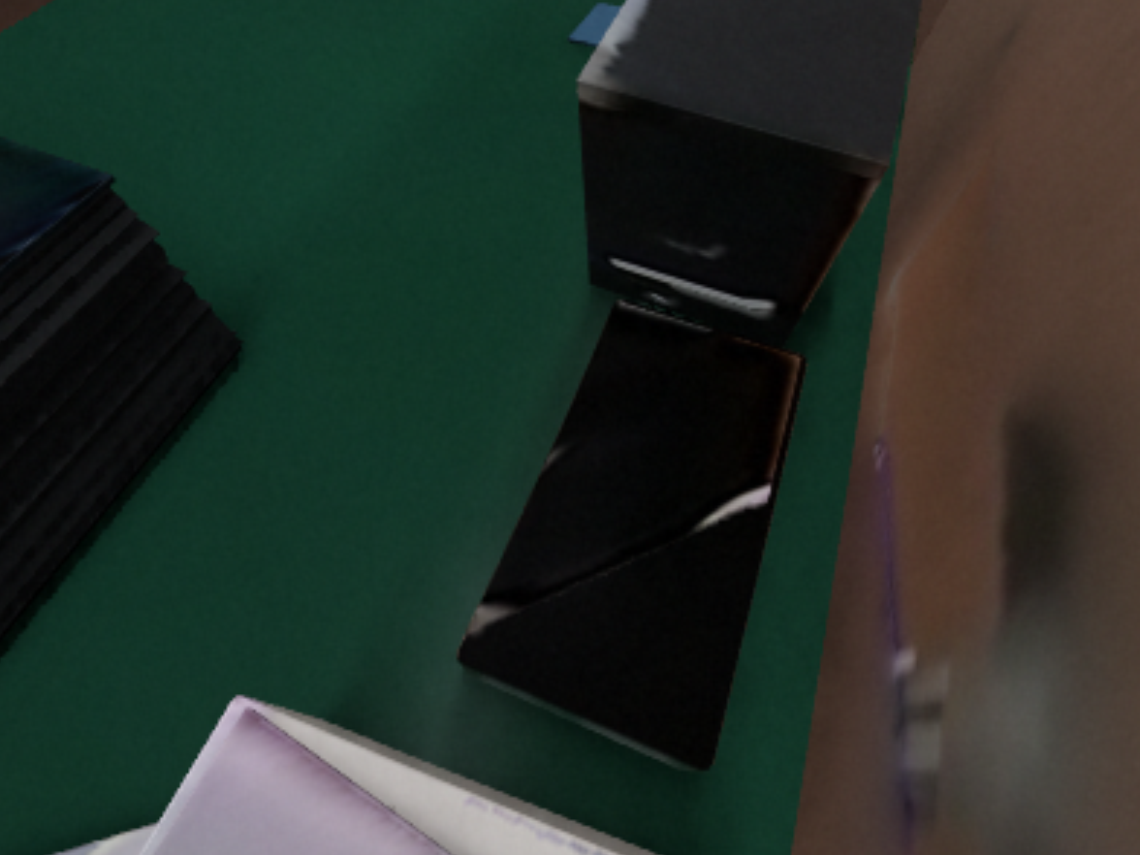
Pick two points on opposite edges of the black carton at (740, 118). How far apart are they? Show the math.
Physical size ≈ 17.5 cm
Opposite edges: (587, 62), (884, 171)
Size in the image = √((884 - 587)² + (171 - 62)²) = 316 px
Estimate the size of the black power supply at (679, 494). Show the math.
Physical size ≈ 25.2 cm
Opposite edges: (578, 723), (749, 337)
Size in the image = √((749 - 578)² + (723 - 337)²) = 422 px
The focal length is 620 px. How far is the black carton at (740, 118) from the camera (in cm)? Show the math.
Depth = focal length · physical size / size in the image = 620 · 17.5 / 316 = 34.3 cm
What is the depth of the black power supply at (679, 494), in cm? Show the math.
Depth = focal length · physical size / size in the image = 620 · 25.2 / 422 = 37.0 cm
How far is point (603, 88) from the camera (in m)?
0.31
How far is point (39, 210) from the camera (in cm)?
32.2
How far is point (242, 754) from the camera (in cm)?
22.4
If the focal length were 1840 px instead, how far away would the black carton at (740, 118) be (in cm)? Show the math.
Depth = focal length · physical size / size in the image = 1840 · 17.5 / 316 = 101.9 cm
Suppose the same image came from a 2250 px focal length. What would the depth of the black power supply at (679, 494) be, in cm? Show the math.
Depth = focal length · physical size / size in the image = 2250 · 25.2 / 422 = 134.4 cm
